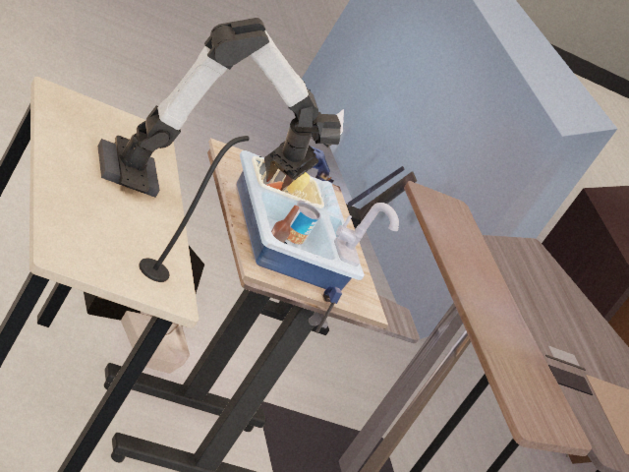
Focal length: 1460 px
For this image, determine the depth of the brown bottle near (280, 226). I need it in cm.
Maybe 342 centimeters.
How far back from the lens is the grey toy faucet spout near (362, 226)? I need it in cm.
344 centimeters.
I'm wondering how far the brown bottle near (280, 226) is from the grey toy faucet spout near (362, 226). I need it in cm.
Best guess: 19 centimeters.
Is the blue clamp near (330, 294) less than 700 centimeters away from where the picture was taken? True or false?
true
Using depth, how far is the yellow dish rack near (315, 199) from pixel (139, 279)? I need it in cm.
Around 63 centimeters, point to point.
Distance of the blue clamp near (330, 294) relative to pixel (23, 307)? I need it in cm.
Somewhere around 73 centimeters.
